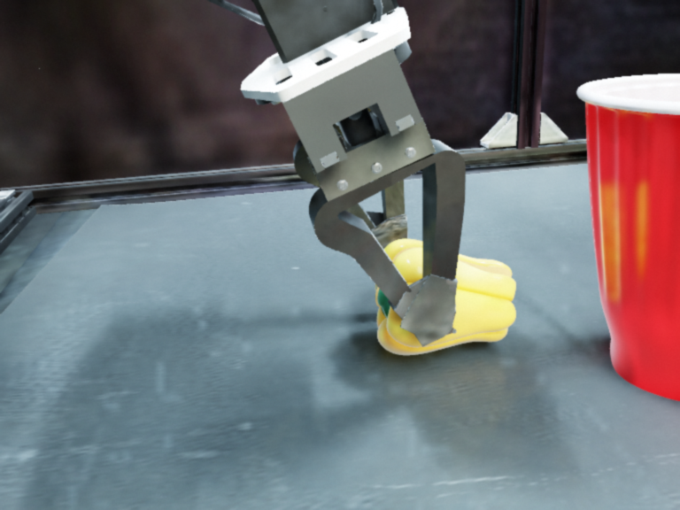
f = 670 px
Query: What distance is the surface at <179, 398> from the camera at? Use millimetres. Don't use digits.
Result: Two hundred seventy-two millimetres
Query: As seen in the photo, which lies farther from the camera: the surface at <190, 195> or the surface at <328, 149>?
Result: The surface at <190, 195>
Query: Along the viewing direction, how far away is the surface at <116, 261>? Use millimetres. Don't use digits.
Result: Four hundred twenty-nine millimetres
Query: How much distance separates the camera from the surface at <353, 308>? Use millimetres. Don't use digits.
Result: Three hundred forty-five millimetres
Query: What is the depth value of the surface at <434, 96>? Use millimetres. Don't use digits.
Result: Five hundred ninety-seven millimetres
